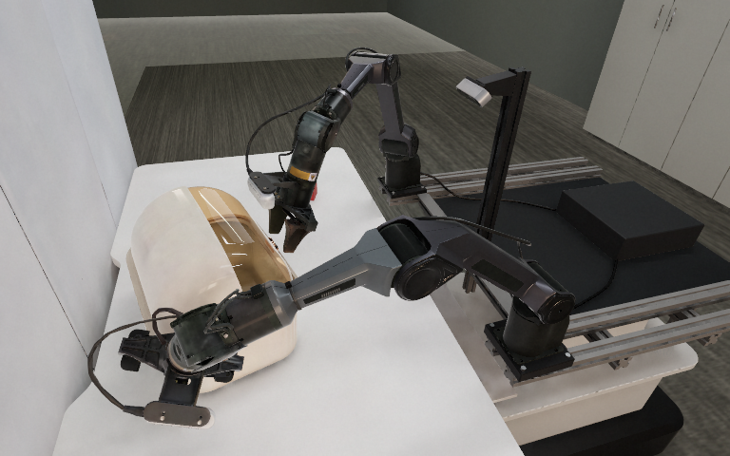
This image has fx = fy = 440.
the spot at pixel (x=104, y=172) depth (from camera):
1.104 meters
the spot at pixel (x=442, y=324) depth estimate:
0.909 meters
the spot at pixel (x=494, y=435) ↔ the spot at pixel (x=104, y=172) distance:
1.062 meters
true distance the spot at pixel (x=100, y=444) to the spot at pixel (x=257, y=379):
0.250 meters
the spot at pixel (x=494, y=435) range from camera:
0.714 meters
